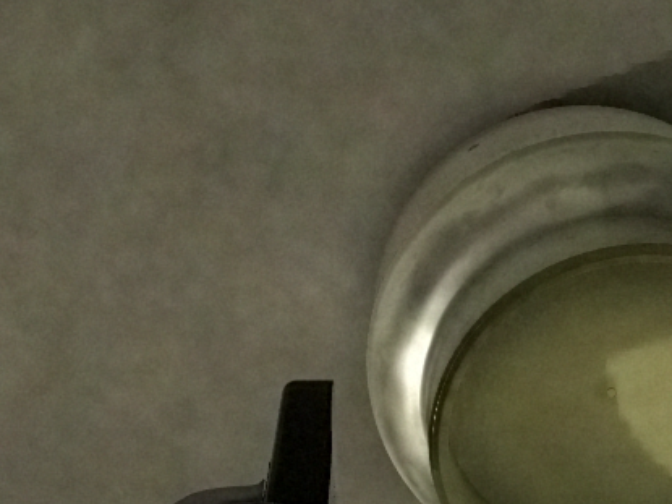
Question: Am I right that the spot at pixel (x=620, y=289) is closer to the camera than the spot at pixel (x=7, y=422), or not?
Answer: yes

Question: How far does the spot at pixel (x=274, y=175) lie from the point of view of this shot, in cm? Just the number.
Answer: 21.4

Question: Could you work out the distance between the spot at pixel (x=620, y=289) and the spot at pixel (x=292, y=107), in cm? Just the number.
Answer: 7.3

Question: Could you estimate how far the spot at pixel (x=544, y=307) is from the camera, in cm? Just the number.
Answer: 17.1

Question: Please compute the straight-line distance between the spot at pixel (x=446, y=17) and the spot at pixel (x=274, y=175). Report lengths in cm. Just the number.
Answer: 4.4

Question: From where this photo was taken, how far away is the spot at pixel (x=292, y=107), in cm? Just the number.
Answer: 21.0

